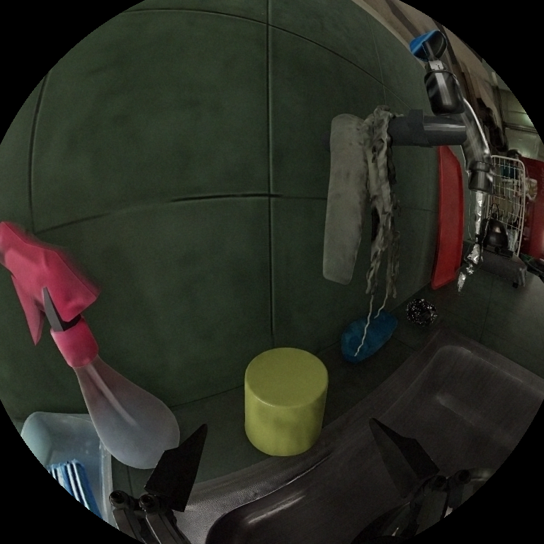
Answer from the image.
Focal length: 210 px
Question: The black kettle at column 494, row 229 is further than the spray bottle at column 149, row 423 by how much?
(a) 37 centimetres (b) 78 centimetres
Answer: a

Question: Which one is closer up, the surface at column 125, row 423 or the surface at column 451, row 252?
(a) the surface at column 451, row 252 (b) the surface at column 125, row 423
Answer: b

Question: Work out how far the grey rag at column 348, row 159 is from the camera's viewpoint.
(a) 9 centimetres (b) 14 centimetres (c) 6 centimetres
Answer: b

Question: For the yellow-green cup at column 282, row 400 and the red tray at column 442, row 276, whose distance to the camera is larger?
(a) the red tray (b) the yellow-green cup
Answer: a

Question: Give the range difference of the surface at column 339, row 144 relative to the surface at column 69, row 291.
(a) 10 centimetres (b) 5 centimetres (c) 7 centimetres (d) 3 centimetres
Answer: c

